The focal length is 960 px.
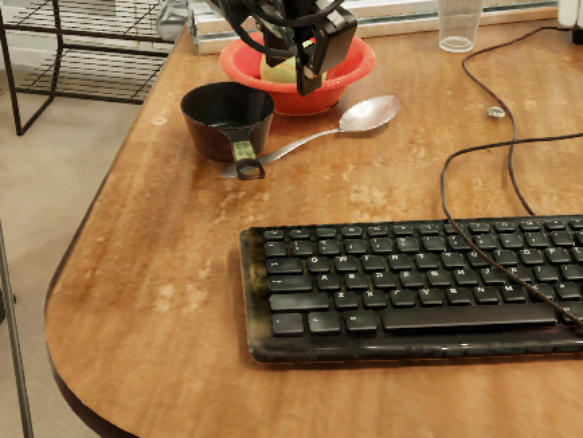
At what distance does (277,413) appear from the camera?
0.58m

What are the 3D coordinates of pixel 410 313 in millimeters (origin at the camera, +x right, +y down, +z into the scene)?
(78, 62, 633)

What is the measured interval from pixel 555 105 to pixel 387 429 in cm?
47.8

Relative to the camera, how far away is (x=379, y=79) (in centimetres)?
98.6

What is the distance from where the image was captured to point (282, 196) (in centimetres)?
79.2

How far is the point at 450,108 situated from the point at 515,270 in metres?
0.30

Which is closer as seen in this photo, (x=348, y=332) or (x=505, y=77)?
(x=348, y=332)

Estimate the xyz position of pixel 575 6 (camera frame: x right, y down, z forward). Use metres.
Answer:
(0.305, -0.229, 1.032)

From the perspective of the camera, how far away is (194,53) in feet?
3.43

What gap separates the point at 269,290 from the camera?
0.65 meters

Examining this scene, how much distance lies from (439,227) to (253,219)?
0.485 ft

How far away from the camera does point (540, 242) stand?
2.285ft

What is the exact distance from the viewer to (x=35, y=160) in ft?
7.96

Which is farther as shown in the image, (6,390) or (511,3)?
(6,390)

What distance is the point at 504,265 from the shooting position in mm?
678

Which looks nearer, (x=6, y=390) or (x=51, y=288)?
(x=51, y=288)

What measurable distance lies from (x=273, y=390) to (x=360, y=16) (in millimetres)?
576
